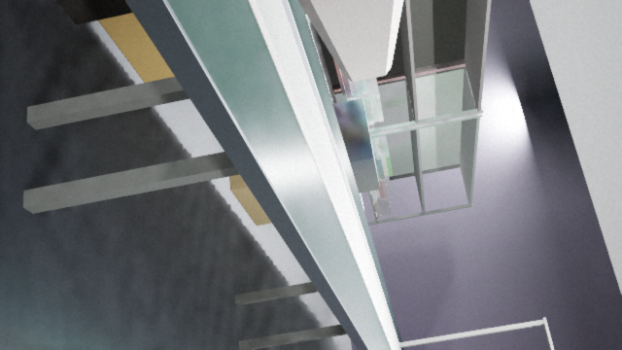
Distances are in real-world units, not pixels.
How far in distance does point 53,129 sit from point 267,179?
1.108m

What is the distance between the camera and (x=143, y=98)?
63.29 inches

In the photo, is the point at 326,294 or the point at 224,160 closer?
the point at 326,294

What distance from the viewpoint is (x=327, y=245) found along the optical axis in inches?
52.79

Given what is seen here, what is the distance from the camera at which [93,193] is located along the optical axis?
5.026 ft

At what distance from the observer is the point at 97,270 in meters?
1.864

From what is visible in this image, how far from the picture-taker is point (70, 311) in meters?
1.674

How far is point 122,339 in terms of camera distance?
1942 mm

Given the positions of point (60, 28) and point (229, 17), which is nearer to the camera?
point (229, 17)

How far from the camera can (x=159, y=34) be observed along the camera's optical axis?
55.6cm

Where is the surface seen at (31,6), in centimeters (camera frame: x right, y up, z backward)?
(-68.6, 41.4, -176.9)

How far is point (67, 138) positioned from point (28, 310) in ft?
1.660

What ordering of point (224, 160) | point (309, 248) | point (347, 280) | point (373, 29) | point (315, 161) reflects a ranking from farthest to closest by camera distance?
point (347, 280), point (224, 160), point (315, 161), point (309, 248), point (373, 29)

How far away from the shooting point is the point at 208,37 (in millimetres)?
648

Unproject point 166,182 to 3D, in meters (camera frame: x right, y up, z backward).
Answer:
(-0.305, -0.015, -1.525)

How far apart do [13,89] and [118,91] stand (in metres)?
0.228

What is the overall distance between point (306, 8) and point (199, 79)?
453mm

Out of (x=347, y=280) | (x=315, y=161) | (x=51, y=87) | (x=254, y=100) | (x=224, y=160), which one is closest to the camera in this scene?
(x=254, y=100)

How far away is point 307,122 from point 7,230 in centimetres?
65.0

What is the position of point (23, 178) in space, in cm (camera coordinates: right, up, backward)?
(-62.7, -0.7, -157.4)

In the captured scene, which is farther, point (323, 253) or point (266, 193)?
point (323, 253)

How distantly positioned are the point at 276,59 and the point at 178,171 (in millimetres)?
504

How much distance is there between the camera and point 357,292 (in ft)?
6.100
